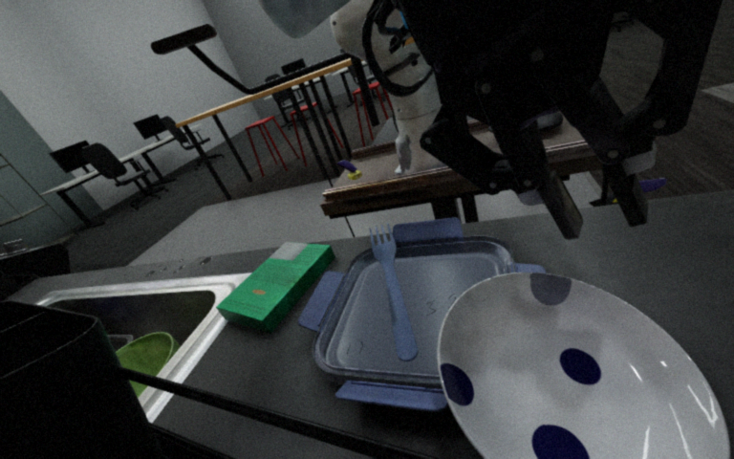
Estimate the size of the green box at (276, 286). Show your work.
True size: about 13.1 cm
Edge pixels: (240, 324), (319, 244)
Size in pixels = sqrt((319 - 240)^2 + (324 - 244)^2) = 112 px
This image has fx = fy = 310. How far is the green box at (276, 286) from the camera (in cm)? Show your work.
Distance from the camera = focal length * true size / size in pixels = 310 * 13.1 / 112 = 36.3 cm
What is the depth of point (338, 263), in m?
0.402
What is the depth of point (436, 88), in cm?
63.4
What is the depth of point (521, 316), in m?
0.220
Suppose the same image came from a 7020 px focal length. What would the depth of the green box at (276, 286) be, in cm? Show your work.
Distance from the camera = focal length * true size / size in pixels = 7020 * 13.1 / 112 = 821.1 cm
